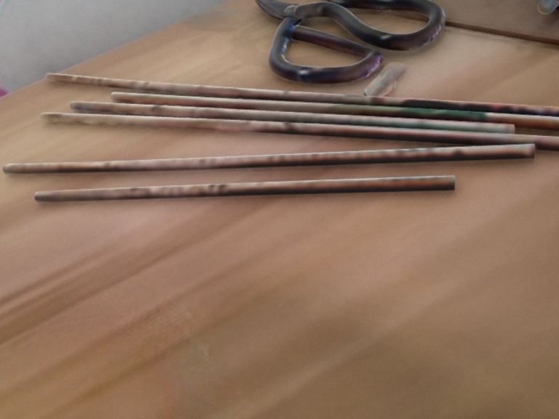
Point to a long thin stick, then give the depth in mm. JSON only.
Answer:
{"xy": [553, 141], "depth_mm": 226}

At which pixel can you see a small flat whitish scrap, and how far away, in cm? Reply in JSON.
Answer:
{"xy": [388, 73], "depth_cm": 30.3}

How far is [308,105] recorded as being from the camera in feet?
0.95

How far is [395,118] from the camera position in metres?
0.26

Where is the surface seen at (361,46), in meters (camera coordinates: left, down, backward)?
(-0.040, -0.081, -0.329)

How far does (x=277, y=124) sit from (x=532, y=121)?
10.0cm

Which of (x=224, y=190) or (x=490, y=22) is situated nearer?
(x=224, y=190)

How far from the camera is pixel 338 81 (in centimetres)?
30.6

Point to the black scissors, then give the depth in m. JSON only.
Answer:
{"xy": [435, 25], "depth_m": 0.315}

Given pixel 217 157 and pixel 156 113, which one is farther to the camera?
pixel 156 113

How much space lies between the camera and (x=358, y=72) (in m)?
0.30

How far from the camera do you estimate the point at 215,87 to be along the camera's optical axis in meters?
0.33

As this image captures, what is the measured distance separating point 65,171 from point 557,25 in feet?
0.76

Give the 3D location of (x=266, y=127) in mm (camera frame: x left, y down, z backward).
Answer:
(6, -35, -283)

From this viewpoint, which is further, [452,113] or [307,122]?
[307,122]

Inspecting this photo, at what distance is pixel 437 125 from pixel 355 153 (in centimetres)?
3.4

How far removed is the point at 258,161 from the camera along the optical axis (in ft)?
0.85

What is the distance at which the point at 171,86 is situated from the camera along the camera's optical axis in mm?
343

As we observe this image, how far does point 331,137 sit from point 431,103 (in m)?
0.04

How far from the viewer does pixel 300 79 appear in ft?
1.03
